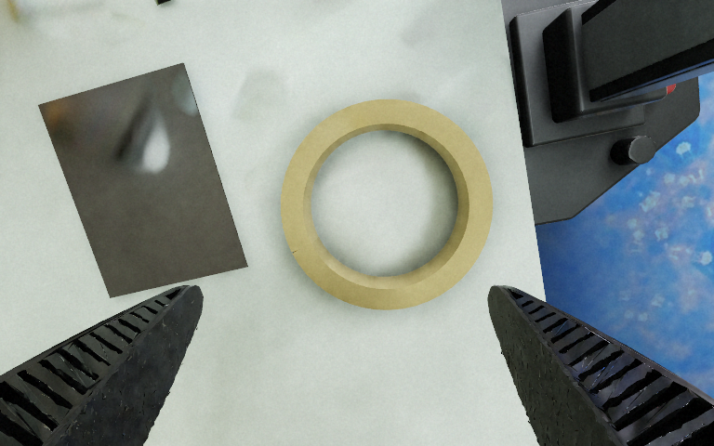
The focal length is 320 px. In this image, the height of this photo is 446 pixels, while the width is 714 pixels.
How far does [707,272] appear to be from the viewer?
94.5cm

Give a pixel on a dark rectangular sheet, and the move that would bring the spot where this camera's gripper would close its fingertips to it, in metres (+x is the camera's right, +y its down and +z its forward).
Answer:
[186, 224], offset (-0.088, -0.011, 0.052)

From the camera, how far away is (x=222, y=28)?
15.8 centimetres

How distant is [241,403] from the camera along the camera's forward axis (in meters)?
0.186

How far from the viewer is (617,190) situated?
3.046 ft

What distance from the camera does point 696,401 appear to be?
6.4 centimetres

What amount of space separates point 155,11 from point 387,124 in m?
0.130

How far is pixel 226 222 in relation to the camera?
0.558 feet

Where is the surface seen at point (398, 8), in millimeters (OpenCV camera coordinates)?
(20, -102, 153)

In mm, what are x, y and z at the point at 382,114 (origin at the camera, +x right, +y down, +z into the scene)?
(11, -47, 139)

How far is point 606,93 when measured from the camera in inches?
19.63

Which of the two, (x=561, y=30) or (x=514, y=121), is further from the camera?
(x=561, y=30)

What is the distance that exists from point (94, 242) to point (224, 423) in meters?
0.127

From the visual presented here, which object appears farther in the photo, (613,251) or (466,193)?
(613,251)

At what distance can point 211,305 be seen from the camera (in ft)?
0.586

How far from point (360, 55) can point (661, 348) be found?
1.336 m

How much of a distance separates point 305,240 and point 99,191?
0.119 metres

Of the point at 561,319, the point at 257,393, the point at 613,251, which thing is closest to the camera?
the point at 561,319
